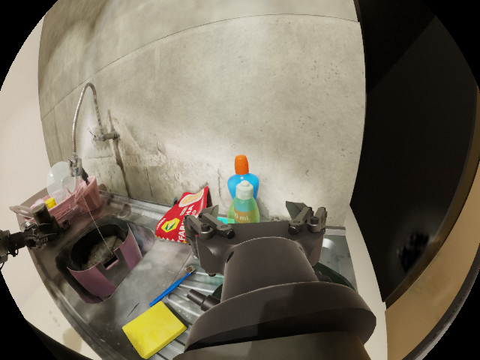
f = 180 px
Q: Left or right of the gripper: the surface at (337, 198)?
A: right
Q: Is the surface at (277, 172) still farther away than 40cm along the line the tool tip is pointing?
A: no
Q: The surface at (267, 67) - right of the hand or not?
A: yes
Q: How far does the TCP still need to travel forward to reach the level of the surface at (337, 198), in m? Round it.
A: 0.21m
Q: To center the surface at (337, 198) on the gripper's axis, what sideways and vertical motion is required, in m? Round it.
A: right: 0.26m; down: 0.05m
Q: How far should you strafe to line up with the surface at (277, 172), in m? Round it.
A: right: 0.09m
